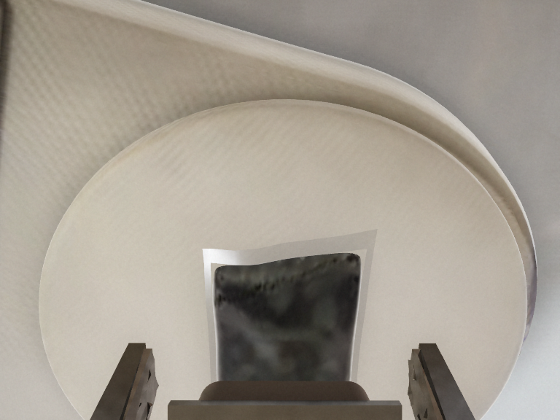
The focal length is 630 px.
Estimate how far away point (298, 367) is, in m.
0.175
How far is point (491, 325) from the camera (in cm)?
18.2
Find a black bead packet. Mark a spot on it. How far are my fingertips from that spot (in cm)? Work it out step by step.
Where the fingertips would meet: at (282, 370), depth ≈ 16.6 cm
Black bead packet: at (257, 301), depth ≈ 16.2 cm
Ahead = object depth − fingertip depth = 16.2 − 16.6 = -0.4 cm
Right of the fingertips ≈ -0.6 cm
Down from the fingertips ≈ -1.9 cm
Total distance = √(ahead² + right² + down²) = √((-0.4)² + (-0.6)² + (-1.9)²) = 2.0 cm
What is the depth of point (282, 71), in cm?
16.1
